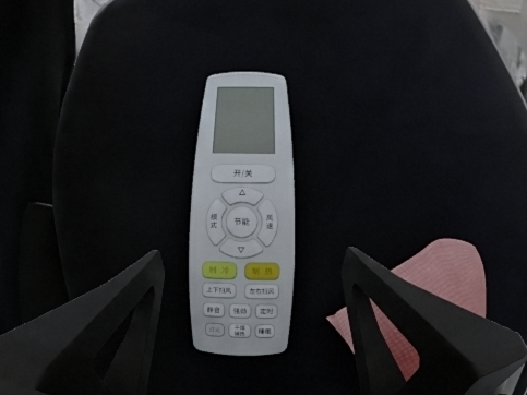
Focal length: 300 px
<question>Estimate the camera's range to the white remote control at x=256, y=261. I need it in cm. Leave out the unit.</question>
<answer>13.4</answer>
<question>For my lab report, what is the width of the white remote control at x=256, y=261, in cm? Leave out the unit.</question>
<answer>5.0</answer>
